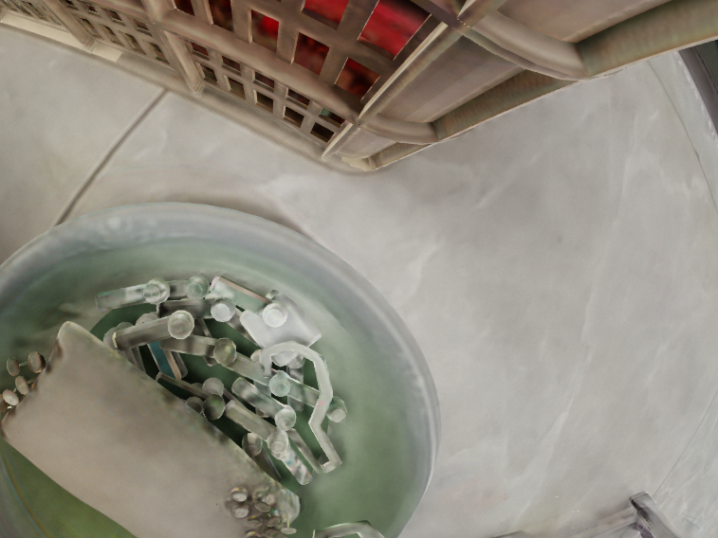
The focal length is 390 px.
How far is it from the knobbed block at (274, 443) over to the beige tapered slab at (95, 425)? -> 4.4 inches
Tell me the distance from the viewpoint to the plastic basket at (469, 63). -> 3.6 inches
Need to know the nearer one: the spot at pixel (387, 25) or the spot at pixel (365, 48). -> the spot at pixel (365, 48)
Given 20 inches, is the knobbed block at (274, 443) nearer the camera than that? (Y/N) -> Y
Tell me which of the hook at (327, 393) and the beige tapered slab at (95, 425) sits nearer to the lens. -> the beige tapered slab
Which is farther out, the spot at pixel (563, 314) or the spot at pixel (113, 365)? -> the spot at pixel (563, 314)
